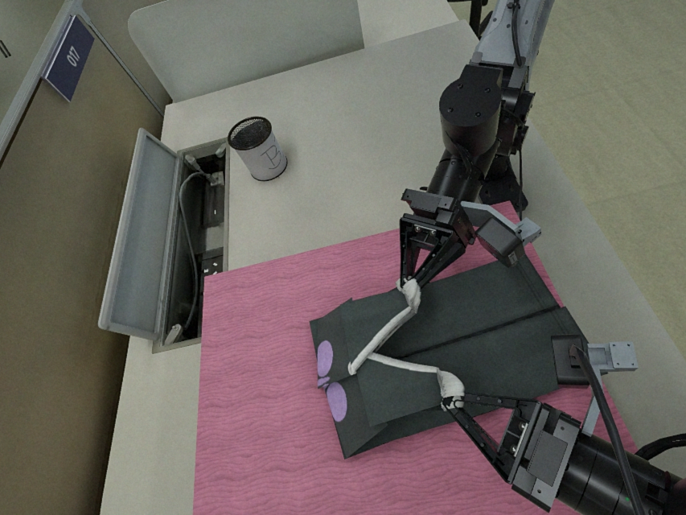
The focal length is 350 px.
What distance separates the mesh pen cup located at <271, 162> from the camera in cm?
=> ~73.7 cm
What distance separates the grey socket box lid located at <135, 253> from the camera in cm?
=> ~66.4 cm
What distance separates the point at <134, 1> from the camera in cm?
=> ~103.3 cm
